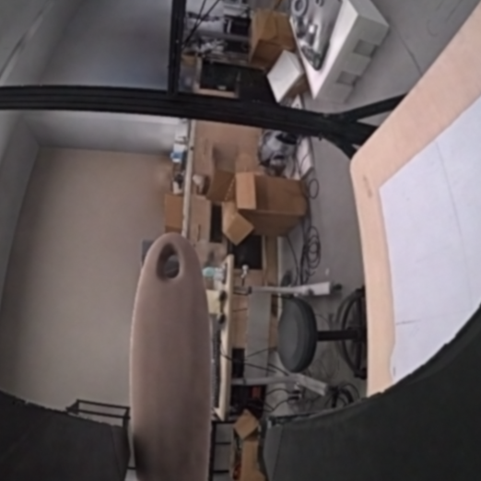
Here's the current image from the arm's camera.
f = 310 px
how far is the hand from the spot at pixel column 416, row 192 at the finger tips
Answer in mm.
376
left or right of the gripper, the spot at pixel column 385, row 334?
right
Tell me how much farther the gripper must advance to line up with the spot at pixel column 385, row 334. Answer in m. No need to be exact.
0.30
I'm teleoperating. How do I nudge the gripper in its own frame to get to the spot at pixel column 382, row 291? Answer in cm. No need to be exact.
right by 27 / down by 6 / forward by 32
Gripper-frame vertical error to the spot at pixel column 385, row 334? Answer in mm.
down by 118
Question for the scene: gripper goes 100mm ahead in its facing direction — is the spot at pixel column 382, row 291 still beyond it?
yes
